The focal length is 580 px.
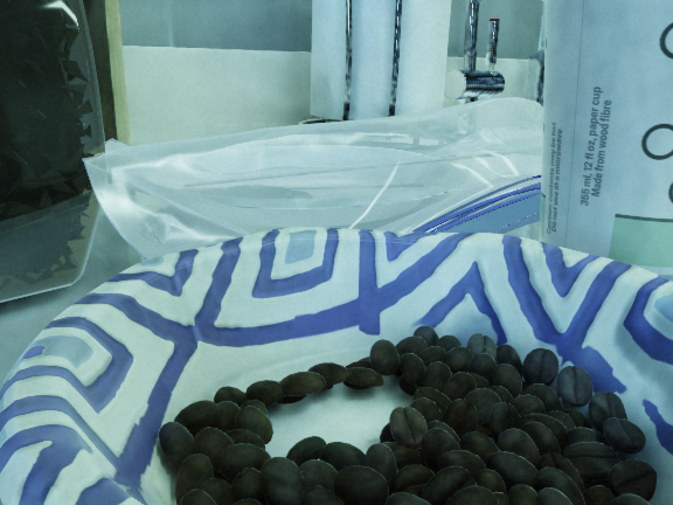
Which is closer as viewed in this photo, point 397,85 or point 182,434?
point 182,434

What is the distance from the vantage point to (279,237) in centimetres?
17.7

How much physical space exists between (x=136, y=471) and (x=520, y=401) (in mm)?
88

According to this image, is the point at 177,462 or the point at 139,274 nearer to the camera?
the point at 177,462

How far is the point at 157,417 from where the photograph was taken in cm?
12.7

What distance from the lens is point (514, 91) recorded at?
0.93 meters

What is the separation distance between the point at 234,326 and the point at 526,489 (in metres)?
0.09

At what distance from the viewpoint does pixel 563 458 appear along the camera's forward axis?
0.398ft

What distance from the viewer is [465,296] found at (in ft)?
0.58

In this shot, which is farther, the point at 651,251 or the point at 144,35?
the point at 144,35

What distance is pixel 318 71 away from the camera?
21.52 inches

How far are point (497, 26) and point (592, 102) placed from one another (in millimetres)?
629

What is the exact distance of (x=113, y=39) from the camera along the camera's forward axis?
364 millimetres

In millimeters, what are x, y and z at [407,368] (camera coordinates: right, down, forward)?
(19, 31, 153)

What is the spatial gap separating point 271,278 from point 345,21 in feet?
1.31

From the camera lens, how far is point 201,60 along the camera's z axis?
541 millimetres

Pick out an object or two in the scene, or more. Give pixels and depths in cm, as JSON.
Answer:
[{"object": "coffee bean", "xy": [178, 450], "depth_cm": 11.8}]

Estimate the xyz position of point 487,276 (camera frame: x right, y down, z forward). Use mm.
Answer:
(45, 7, 175)
